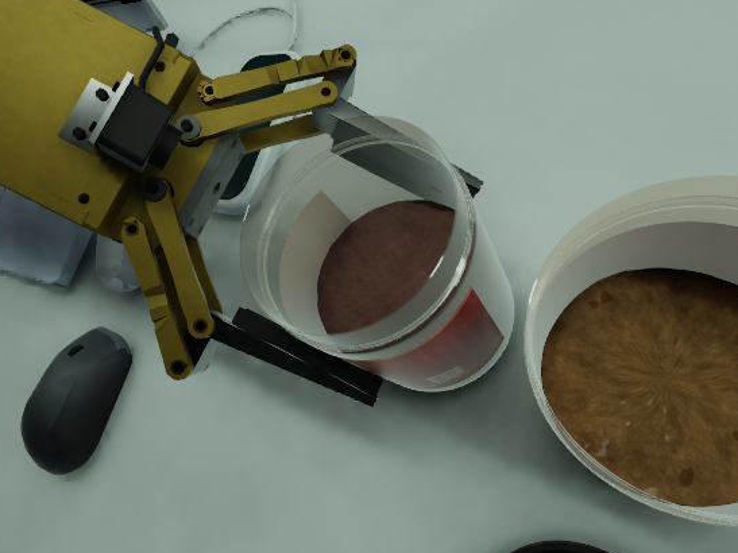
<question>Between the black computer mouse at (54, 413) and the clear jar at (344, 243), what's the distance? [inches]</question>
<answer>9.1 inches.</answer>
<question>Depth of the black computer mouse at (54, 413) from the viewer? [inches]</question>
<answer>12.1 inches.</answer>
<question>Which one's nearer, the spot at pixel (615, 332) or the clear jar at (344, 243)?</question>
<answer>The spot at pixel (615, 332).</answer>
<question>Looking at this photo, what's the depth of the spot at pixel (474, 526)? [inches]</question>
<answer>8.8 inches.</answer>
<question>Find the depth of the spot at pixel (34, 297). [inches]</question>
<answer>16.3 inches.</answer>
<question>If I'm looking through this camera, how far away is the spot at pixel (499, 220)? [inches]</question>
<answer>10.6 inches.</answer>
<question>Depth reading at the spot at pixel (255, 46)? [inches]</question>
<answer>16.0 inches.</answer>
